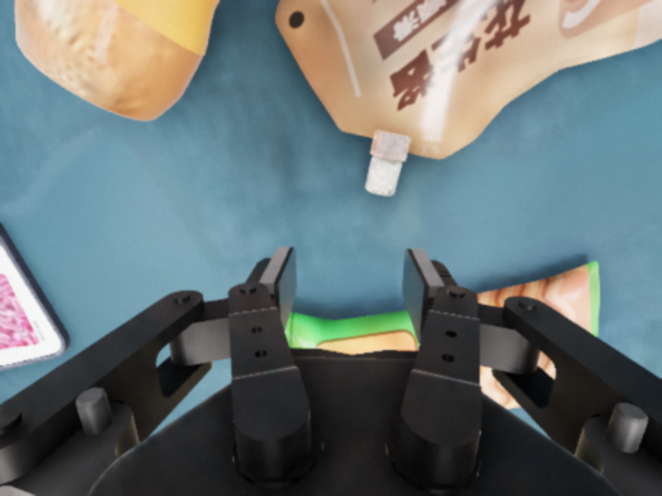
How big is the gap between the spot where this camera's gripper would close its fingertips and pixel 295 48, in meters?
0.12

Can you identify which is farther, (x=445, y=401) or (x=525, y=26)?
(x=525, y=26)

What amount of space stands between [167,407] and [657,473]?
4.14 inches

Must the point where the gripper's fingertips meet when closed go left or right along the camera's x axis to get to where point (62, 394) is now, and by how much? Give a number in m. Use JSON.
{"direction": "left", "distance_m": 0.060}

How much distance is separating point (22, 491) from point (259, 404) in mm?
43

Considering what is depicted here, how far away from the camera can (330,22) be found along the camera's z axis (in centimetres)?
17.9

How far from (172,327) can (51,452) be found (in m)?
0.04

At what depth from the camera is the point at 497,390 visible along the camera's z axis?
0.711ft

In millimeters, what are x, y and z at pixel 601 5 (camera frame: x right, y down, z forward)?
(118, -105, 161)

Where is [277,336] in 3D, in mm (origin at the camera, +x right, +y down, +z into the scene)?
(-12, 19, 82)

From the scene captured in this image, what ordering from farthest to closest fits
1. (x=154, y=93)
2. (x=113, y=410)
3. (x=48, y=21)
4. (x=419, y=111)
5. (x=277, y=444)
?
(x=419, y=111) → (x=154, y=93) → (x=48, y=21) → (x=113, y=410) → (x=277, y=444)

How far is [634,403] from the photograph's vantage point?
0.07 meters

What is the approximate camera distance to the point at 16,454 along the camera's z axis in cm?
6.2

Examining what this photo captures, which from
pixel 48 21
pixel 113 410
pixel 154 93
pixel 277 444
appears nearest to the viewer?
pixel 277 444

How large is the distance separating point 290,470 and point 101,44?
6.29 inches

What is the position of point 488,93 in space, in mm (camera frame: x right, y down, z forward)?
(76, -75, 180)

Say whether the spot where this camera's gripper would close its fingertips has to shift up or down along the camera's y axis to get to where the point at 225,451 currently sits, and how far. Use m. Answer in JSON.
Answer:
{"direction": "down", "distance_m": 0.023}

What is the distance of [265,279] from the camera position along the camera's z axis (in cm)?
12.2

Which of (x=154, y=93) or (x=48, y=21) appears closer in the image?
(x=48, y=21)

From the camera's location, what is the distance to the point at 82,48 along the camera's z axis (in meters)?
0.14

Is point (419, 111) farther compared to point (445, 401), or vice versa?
point (419, 111)

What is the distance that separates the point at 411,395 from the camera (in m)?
0.06

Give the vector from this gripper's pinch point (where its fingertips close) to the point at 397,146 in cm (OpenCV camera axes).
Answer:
(2.6, -6.2, 3.5)

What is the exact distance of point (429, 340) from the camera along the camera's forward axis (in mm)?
80

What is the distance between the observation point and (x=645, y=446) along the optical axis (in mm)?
68

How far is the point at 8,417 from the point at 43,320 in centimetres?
23.7
